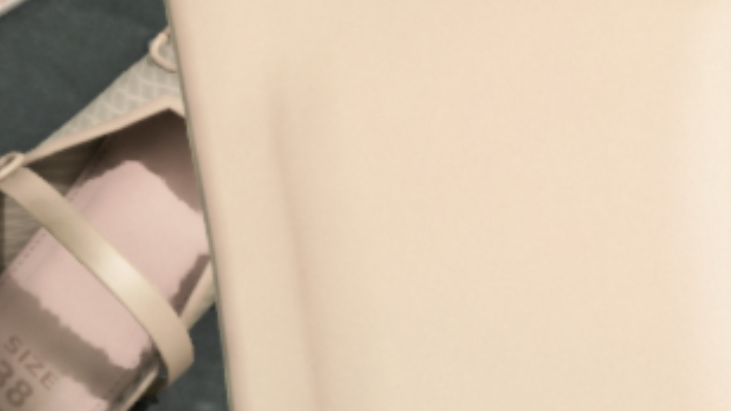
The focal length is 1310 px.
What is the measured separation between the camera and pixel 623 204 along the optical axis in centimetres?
13.6

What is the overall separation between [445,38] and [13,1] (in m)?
0.39

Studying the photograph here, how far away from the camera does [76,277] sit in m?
0.48

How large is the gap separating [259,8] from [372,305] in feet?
0.12

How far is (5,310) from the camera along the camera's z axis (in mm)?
481

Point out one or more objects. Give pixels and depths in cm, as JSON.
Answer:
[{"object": "pink sandal", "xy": [48, 364], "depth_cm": 47.7}]

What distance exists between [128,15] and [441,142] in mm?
373

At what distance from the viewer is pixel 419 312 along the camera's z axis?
137mm

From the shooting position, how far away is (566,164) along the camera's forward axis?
137mm

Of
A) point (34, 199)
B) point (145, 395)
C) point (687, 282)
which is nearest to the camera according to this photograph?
point (687, 282)

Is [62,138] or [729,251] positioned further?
[62,138]

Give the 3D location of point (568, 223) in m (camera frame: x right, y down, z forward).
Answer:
(0.021, 0.002, 0.136)

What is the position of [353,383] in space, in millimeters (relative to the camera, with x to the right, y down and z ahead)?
(-1, 19, 137)

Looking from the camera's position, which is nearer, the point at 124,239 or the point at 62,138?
the point at 62,138

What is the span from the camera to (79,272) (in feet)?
1.57

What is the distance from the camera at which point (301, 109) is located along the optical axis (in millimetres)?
144

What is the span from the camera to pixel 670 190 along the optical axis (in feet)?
0.44
